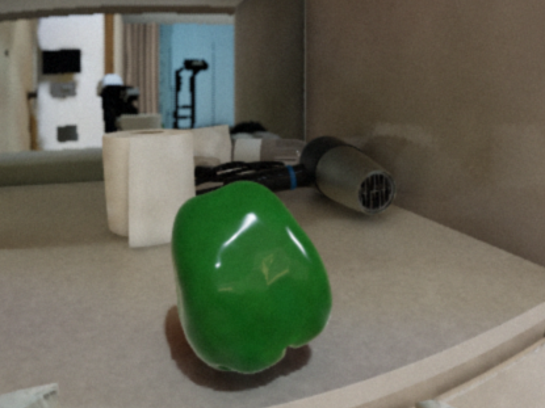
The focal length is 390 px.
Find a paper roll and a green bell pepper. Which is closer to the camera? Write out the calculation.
Paper roll: pixel (135, 162), depth ≈ 34.5 cm
Green bell pepper: pixel (238, 320), depth ≈ 14.6 cm
Depths: 14.6 < 34.5
Closer: green bell pepper
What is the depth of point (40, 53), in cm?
55.6
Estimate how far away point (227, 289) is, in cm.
14.7
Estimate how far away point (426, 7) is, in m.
0.395
